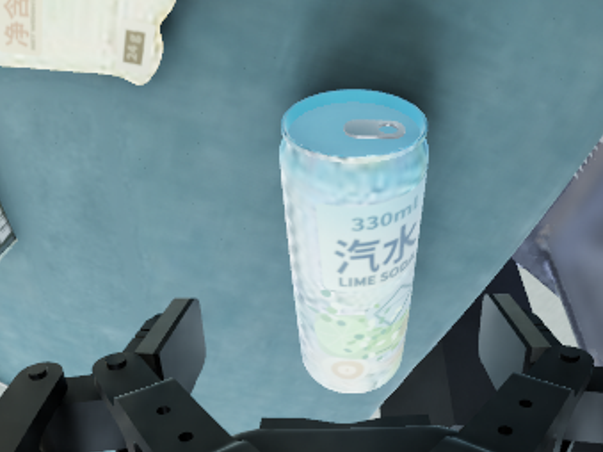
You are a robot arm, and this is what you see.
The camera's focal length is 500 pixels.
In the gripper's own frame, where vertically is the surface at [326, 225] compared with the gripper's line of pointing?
up by 2.2 cm
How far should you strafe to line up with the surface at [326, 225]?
left by 0.5 cm
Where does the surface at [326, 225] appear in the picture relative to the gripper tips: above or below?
above
